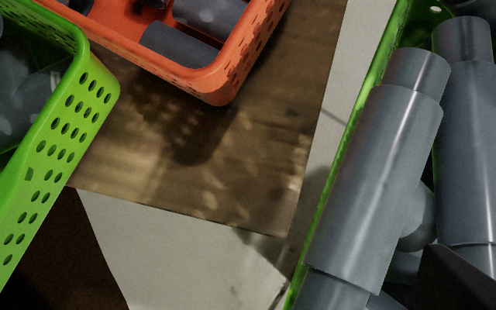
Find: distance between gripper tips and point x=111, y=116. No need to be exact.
The gap is 29 centimetres.
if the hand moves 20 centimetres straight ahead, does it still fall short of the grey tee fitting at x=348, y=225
No
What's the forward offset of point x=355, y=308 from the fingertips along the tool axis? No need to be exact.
9 centimetres forward.
